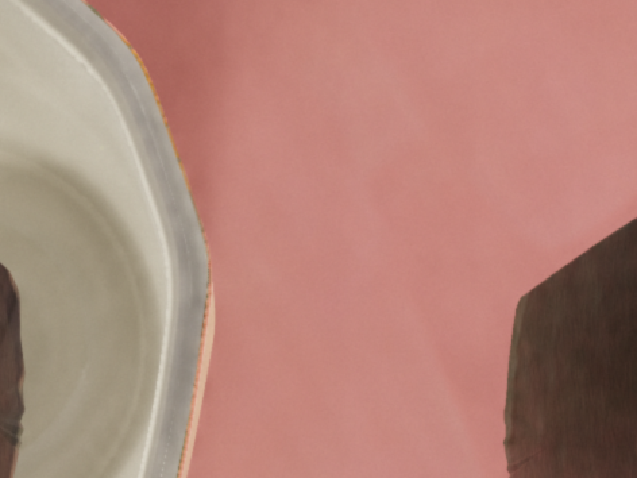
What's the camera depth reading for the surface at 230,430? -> Approx. 23.1 centimeters.
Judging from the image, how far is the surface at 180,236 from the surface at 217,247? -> Approx. 11.4 centimeters.
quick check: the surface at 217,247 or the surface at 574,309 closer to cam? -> The surface at 574,309.
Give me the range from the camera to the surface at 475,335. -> Approx. 23.4 centimeters.
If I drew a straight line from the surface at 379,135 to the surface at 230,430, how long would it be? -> Approx. 5.3 centimeters.
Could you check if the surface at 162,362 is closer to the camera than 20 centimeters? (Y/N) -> Y.
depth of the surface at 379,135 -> Approx. 23.7 centimeters.
